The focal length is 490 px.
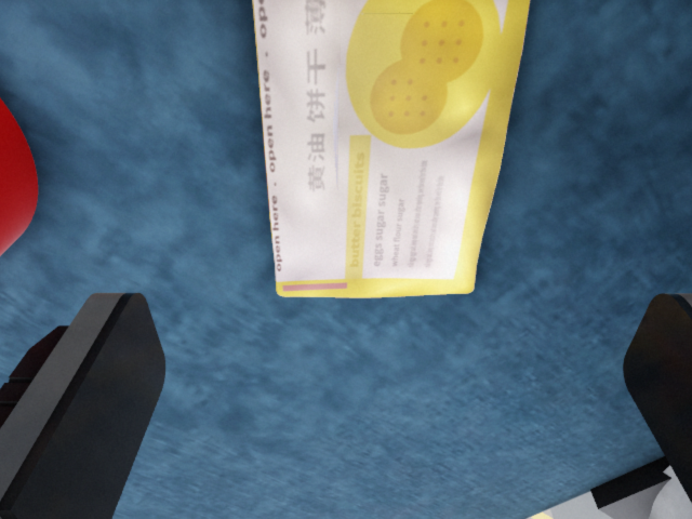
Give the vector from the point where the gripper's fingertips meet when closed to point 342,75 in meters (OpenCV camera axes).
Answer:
(-0.010, -0.065, 0.058)

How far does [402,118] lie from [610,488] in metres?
0.284

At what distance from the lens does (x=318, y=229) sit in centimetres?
18.2

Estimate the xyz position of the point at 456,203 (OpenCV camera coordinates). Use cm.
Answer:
(4.0, -2.0, 17.4)

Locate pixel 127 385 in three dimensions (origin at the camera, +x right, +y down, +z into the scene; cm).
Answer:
(-3.4, 1.9, 7.6)

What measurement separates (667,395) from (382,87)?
11.3 cm

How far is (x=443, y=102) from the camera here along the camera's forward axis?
6.01 inches

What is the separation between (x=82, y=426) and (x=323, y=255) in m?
0.130

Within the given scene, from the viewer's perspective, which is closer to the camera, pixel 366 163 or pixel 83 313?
pixel 83 313

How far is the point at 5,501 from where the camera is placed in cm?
5.1

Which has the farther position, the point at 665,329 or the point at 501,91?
the point at 501,91

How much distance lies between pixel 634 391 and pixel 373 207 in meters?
0.108

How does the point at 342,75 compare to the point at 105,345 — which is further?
the point at 342,75

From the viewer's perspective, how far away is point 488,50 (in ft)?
0.471

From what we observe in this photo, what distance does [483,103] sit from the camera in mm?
153

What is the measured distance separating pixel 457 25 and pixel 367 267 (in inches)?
3.58

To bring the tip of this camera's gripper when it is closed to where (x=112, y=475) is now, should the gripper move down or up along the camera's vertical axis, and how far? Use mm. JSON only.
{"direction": "down", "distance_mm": 22}

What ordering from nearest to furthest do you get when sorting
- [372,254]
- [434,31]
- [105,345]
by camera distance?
[105,345] → [434,31] → [372,254]

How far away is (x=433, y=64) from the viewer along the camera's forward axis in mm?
146

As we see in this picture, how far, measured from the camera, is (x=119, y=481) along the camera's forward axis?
0.073m

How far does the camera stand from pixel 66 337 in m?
0.070

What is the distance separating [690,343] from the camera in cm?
7.2

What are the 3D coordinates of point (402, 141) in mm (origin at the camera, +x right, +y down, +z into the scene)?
(19, -39, 161)

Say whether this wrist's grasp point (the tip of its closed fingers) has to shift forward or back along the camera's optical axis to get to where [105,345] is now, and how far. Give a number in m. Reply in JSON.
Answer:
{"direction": "back", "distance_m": 0.021}

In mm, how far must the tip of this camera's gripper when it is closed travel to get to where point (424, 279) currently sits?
106

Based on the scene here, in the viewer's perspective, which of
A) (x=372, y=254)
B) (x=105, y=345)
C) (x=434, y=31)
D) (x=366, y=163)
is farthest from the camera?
(x=372, y=254)
